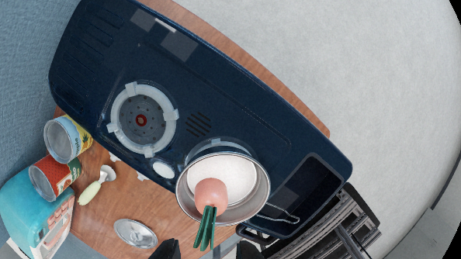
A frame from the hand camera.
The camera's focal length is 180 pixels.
- fingertip proximity the toy stove seen at (145, 108) or point (186, 152): Point (186, 152)
- the silver pot seen at (256, 183) in-plane end effector correction: Right 5.4 centimeters; up 2.0 centimeters
- the spoon side relative to gripper (left/right): Left
- forward gripper travel left to the spoon: 14.1 centimeters
- left or right from the fingertips to the tomato sauce can seen at (40, 175): Left
